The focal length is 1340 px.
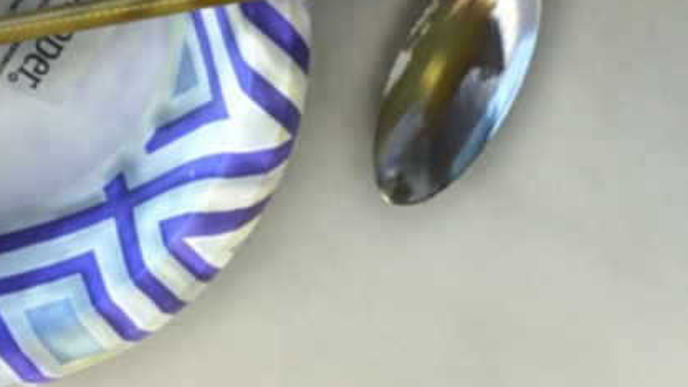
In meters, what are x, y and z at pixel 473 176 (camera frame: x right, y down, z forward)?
(0.029, -0.004, 0.300)

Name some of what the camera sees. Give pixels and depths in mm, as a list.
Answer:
- metal spoon (449,42): 288 mm

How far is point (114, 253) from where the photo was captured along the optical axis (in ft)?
0.903

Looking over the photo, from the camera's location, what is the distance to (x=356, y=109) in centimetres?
29.5

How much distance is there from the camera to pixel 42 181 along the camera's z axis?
0.296 m

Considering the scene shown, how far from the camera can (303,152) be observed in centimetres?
29.7

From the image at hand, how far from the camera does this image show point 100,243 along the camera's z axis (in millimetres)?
281

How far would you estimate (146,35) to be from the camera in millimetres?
287

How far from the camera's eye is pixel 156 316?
26.8 centimetres

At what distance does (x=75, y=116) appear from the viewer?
29.2 cm
